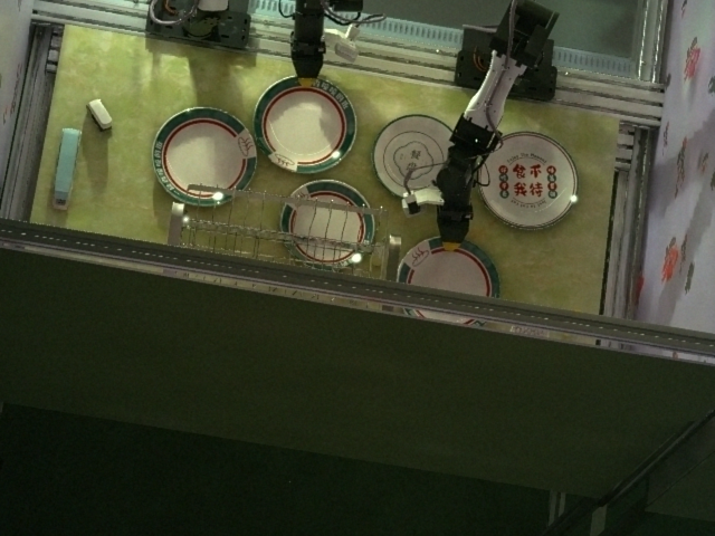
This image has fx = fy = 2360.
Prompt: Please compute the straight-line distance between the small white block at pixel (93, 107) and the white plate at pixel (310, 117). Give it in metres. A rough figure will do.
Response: Approx. 0.4 m

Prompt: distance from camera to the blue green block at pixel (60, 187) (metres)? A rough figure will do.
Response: Approx. 4.4 m

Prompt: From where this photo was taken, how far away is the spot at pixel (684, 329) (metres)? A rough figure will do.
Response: Approx. 3.5 m

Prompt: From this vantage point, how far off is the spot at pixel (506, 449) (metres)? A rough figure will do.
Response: Approx. 4.2 m

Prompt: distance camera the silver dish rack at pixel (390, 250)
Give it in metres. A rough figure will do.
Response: Approx. 4.1 m

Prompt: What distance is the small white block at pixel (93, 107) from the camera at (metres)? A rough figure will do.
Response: Approx. 4.5 m

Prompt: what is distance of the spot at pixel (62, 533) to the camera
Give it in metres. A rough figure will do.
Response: Approx. 5.1 m

